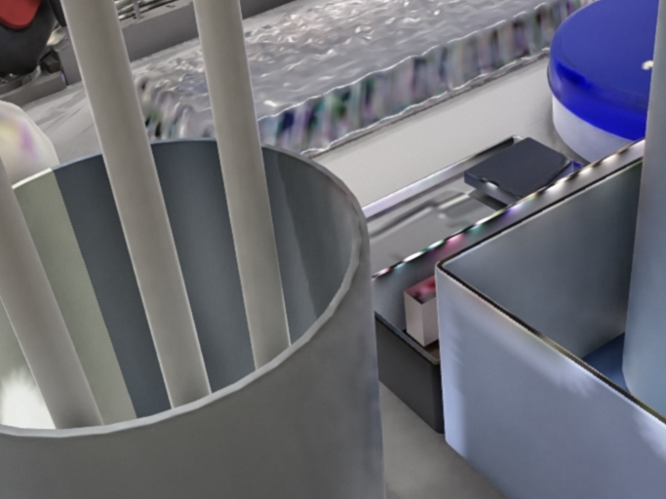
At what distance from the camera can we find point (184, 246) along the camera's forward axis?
14.1 centimetres

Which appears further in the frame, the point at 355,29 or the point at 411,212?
the point at 355,29

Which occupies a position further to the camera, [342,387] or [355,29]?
[355,29]

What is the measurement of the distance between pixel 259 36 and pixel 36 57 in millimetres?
88

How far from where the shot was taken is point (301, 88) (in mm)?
278

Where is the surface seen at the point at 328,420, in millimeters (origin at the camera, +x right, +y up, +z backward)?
(-1, -19, -98)

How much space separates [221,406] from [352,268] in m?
0.03

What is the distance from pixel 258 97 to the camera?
276mm

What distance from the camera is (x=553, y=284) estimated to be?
16.6 centimetres

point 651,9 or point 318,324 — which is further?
point 651,9

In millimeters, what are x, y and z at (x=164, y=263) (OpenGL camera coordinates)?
(-22, -2, -109)

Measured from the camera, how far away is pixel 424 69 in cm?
28.8

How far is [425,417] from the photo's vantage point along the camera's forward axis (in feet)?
0.57

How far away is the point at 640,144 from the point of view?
216 millimetres

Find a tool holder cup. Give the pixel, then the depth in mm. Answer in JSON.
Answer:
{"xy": [169, 338], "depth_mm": 113}

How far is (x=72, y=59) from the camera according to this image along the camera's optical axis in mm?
332

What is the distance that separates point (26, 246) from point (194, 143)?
4.2 centimetres

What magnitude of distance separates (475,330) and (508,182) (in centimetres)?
9.1
